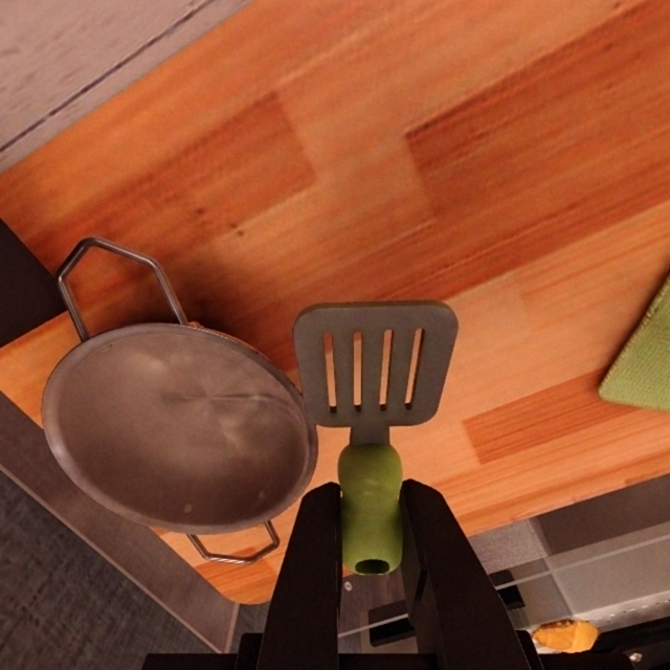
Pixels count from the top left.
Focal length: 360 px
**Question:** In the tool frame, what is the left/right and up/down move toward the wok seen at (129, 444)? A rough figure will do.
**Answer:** 10 cm to the left and 2 cm down

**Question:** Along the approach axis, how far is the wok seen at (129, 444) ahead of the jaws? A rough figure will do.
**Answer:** 4 cm

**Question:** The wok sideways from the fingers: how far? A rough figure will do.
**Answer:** 10 cm to the left

